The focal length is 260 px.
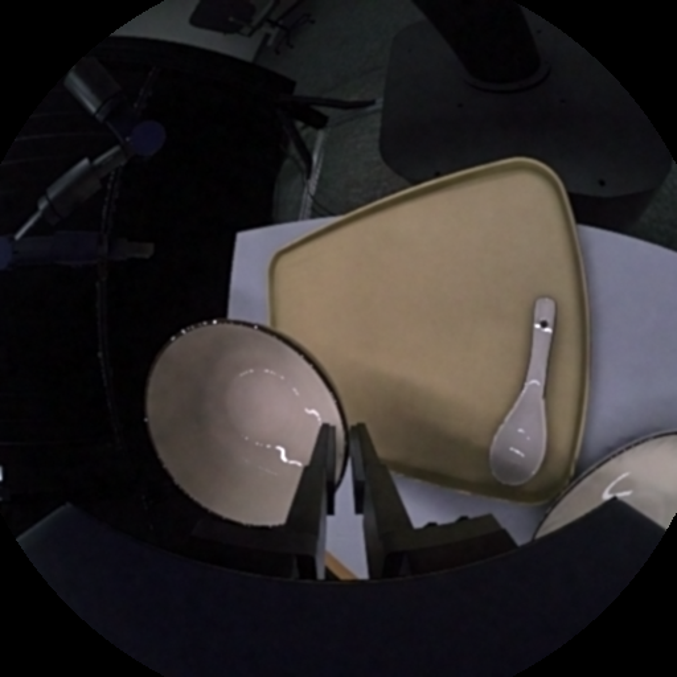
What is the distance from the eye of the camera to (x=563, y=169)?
0.716 feet

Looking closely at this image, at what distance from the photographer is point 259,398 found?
16.6 centimetres

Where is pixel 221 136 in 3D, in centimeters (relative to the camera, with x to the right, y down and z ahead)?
(-73.9, -127.3, 119.3)

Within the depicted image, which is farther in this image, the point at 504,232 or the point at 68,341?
the point at 68,341

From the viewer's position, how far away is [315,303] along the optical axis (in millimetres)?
318

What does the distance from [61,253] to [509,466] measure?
0.58 m

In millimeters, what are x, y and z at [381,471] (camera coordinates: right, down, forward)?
(13, 42, 74)

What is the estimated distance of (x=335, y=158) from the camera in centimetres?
111.2

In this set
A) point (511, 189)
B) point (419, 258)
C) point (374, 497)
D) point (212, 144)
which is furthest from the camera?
point (212, 144)

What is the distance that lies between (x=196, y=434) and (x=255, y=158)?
1.78 metres

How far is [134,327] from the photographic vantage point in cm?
102.9

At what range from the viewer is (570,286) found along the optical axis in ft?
0.42

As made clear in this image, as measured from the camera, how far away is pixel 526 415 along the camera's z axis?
0.15m

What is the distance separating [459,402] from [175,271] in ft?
4.47

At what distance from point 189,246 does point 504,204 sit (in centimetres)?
138.3

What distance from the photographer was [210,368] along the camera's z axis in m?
0.16

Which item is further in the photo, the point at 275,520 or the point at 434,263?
the point at 434,263
